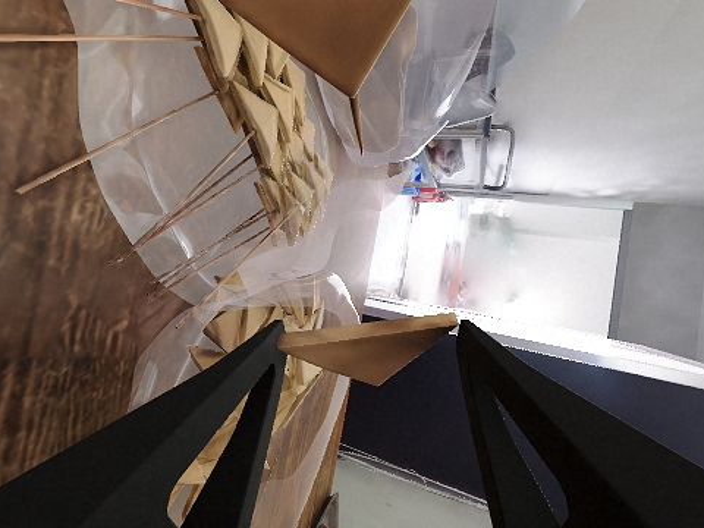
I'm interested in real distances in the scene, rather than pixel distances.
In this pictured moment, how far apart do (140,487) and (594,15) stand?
195.9 cm

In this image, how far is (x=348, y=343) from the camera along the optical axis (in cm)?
10.4

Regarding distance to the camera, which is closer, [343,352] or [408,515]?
[343,352]

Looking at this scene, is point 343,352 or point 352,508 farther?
point 352,508

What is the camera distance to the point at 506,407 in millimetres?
69

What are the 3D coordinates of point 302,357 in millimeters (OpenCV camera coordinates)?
(-16, 32, 104)

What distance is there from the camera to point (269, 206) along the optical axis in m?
0.30

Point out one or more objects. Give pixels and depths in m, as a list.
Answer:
- tan triangular block (361, 360): 0.110 m

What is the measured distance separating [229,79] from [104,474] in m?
0.26

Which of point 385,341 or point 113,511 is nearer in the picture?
point 113,511

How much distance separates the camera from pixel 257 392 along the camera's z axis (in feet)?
0.32

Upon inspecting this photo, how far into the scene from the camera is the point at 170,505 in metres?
0.26

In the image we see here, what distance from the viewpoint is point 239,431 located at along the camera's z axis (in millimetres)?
91

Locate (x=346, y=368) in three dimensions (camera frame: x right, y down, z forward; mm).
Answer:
(-1, 38, 111)

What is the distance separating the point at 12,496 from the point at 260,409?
55mm

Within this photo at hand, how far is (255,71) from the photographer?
0.24m

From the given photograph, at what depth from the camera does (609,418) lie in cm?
5.1

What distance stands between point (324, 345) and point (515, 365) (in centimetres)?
5.8
